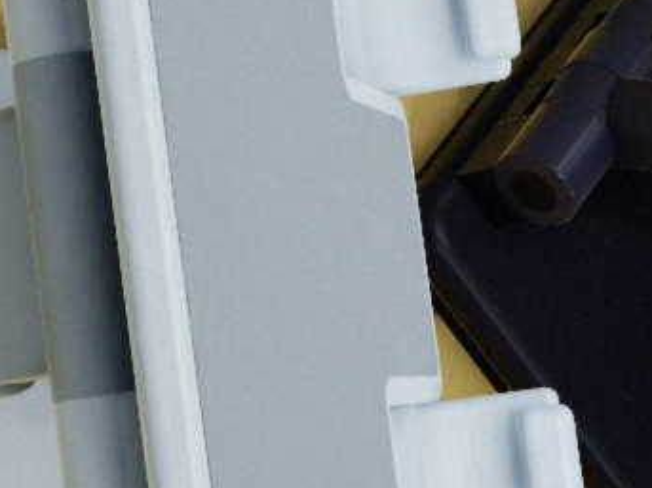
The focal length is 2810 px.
| camera proximity pixel column 37, row 177 vs pixel column 573, row 69 | pixel column 37, row 177 |
| camera proximity pixel column 316, row 23 vs pixel column 578, row 276 | pixel column 316, row 23 |
| camera proximity pixel column 519, row 107 vs the white phone stand @ column 115, row 192 | white phone stand @ column 115, row 192 |
| camera proximity pixel column 440, row 23 vs pixel column 8, row 190 | pixel column 8, row 190 |
| pixel column 316, row 23 → the white phone stand @ column 115, row 192 length (millimeters) | 60 |
